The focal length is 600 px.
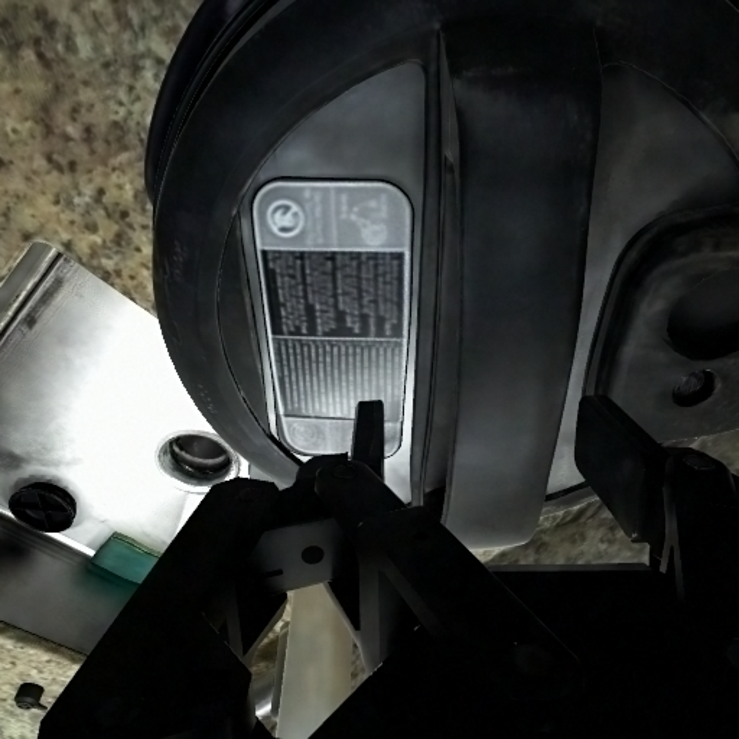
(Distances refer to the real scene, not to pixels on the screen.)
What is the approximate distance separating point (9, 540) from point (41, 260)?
427 millimetres

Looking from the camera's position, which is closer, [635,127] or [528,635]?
[528,635]

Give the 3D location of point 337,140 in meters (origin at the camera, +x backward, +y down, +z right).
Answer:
(-0.164, -0.063, -0.009)

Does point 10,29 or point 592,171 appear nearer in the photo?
point 592,171

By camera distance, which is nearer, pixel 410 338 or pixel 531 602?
pixel 531 602

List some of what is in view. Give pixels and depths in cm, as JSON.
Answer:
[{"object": "black sink drain stopper", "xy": [51, 504], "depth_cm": 80.1}]

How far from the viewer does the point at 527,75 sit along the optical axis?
13.4 centimetres

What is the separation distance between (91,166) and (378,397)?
0.30m

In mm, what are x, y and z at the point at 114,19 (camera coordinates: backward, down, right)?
(-347, -203, -147)

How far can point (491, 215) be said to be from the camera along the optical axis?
0.13 metres

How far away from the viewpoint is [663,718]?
0.07 m

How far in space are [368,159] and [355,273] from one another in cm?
3.4

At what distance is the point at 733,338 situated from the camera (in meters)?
0.19

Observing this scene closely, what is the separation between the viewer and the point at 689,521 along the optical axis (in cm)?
9.7

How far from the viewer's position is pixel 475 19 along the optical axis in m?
0.14

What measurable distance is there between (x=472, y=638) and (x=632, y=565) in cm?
4.1

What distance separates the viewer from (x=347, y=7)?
150 mm

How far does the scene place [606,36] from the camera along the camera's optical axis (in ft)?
0.49
